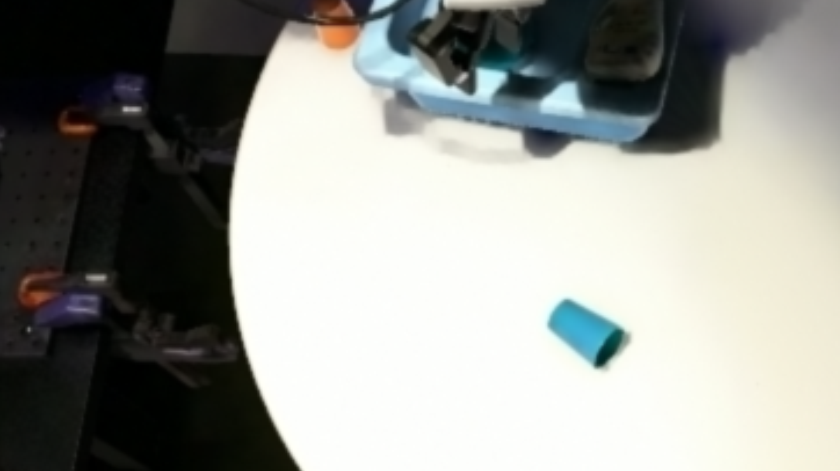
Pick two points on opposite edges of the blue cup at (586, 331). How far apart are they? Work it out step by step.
Actual size ≈ 6.3 cm
Opposite edges: (554, 310), (616, 352)
Size in pixels = sqrt((616 - 554)^2 + (352 - 310)^2) = 75 px
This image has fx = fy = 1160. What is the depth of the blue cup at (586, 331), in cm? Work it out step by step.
Distance from the camera = focal length * actual size / size in pixels = 1160 * 6.3 / 75 = 97.4 cm
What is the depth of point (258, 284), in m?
1.033
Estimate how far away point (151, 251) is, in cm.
227.3
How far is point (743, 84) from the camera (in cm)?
104.3
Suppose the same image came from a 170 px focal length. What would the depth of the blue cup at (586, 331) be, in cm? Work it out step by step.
Distance from the camera = focal length * actual size / size in pixels = 170 * 6.3 / 75 = 14.3 cm
